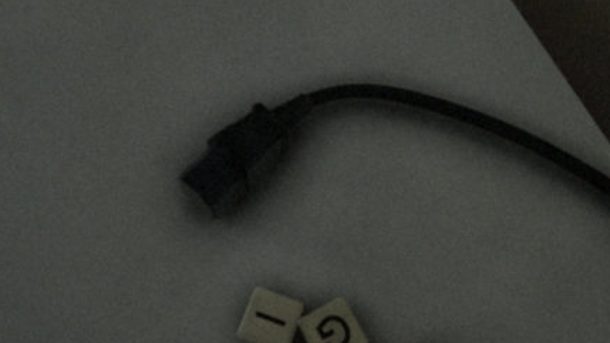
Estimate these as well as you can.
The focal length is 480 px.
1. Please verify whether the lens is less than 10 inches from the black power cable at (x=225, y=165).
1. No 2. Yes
2
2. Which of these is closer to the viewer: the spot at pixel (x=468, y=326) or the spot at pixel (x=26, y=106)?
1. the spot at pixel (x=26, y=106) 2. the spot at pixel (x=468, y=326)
2
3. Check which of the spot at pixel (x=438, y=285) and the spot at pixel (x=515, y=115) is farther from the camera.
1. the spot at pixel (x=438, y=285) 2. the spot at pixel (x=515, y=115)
2
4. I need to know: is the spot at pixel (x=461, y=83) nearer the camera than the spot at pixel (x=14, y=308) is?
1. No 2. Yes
1
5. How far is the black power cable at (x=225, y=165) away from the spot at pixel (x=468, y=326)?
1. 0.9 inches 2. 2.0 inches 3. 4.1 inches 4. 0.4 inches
3
